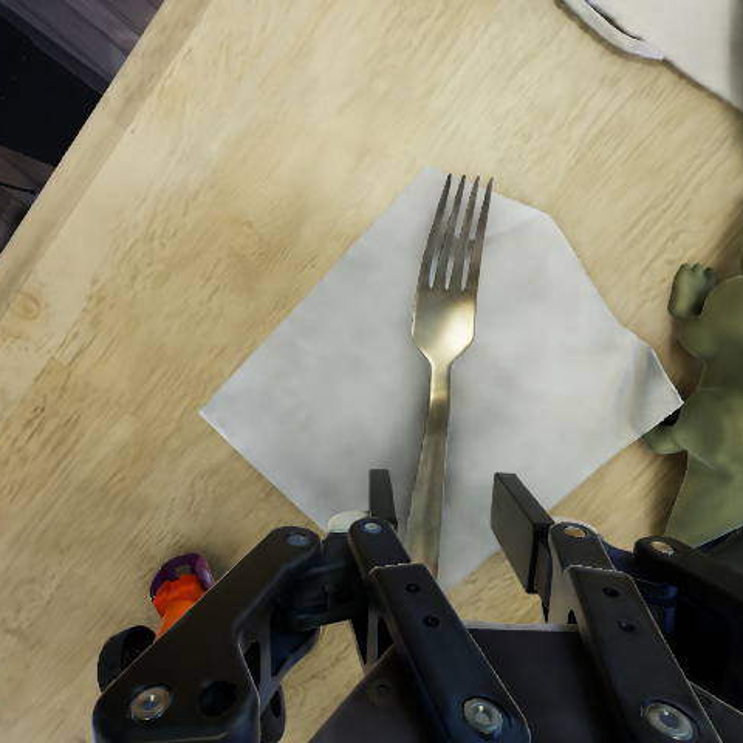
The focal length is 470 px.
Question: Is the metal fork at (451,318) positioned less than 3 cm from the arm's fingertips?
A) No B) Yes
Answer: A

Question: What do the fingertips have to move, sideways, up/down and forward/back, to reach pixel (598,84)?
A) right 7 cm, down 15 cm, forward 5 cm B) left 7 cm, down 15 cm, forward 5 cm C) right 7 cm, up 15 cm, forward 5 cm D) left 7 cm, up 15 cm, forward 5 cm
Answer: C

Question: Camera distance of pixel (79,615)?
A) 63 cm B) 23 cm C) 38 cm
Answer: B

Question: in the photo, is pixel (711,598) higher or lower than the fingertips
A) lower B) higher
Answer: A

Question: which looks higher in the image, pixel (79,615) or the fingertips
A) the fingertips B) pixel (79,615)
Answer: A

